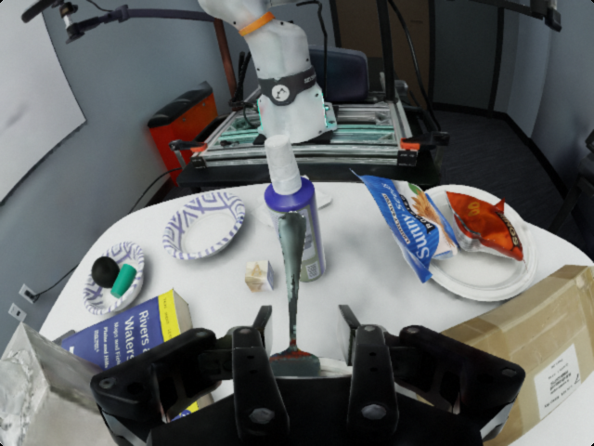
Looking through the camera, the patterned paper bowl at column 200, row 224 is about 17.5 inches away.
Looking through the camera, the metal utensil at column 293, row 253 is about 7.0 inches away.
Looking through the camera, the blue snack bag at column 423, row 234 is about 9.8 inches away.
